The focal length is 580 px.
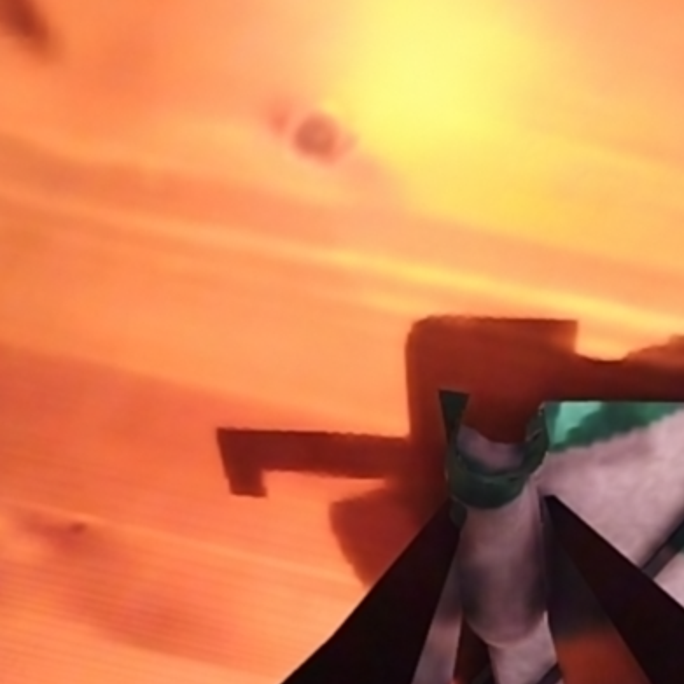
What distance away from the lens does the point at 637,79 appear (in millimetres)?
75

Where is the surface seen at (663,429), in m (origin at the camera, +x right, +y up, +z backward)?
(0.052, -0.014, -0.083)

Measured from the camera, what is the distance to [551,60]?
7.8cm

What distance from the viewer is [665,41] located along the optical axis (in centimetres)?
7.2

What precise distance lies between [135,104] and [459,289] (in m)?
0.058

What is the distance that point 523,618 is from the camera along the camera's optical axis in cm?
7.7

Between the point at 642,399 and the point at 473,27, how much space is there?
6.7cm

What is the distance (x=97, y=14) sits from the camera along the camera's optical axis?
0.096 metres

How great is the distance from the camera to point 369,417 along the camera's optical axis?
0.115m

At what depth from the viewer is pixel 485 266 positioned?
0.094 meters

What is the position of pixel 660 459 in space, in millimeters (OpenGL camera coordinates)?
(52, -19, -84)

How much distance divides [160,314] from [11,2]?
5.0 cm

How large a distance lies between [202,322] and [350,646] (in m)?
0.072

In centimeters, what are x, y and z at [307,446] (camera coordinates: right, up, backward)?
(-0.5, -2.2, -12.3)

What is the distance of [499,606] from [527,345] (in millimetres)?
44

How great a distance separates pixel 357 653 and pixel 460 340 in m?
0.058

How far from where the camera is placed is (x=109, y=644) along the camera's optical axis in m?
0.176

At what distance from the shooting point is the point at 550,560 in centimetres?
8.0
